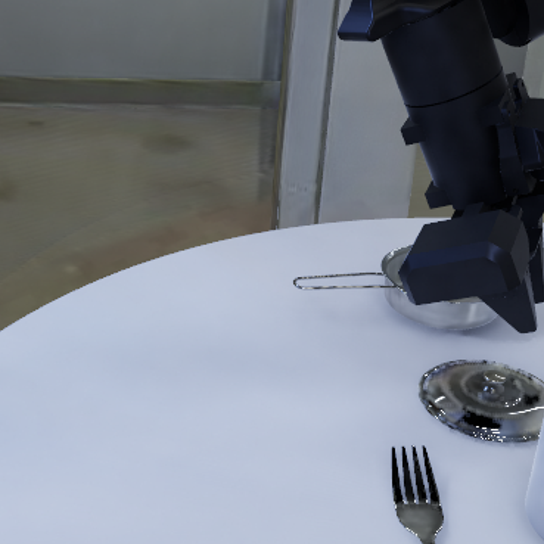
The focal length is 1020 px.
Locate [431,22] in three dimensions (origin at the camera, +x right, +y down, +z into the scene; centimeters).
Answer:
(8.2, -12.8, 52.1)

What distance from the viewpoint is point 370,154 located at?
1.793m

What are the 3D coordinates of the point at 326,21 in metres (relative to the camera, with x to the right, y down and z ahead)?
(0.090, -0.412, 1.671)

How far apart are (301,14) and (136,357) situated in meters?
1.094

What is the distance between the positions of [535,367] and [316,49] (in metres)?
1.080

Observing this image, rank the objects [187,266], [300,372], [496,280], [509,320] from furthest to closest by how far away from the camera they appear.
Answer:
[187,266]
[300,372]
[509,320]
[496,280]

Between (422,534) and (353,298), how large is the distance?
10.58 inches

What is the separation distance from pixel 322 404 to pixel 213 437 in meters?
0.078

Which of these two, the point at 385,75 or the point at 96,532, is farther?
the point at 385,75

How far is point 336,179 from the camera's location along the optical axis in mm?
1802

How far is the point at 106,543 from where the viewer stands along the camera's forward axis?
20.58 inches

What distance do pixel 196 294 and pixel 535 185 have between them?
0.897 ft

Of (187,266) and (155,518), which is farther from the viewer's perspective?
(187,266)

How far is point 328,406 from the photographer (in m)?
0.647

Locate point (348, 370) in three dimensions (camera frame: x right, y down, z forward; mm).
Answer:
(52, 66, 686)

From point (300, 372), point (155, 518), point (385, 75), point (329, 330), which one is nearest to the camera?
point (155, 518)

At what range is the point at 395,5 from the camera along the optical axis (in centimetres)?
52.0

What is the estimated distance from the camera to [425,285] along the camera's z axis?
1.727 ft

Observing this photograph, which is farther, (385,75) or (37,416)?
(385,75)

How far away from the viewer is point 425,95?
0.542 metres

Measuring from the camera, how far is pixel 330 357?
70.0 centimetres

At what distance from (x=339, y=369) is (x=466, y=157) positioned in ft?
0.642

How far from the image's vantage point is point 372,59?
5.625 feet
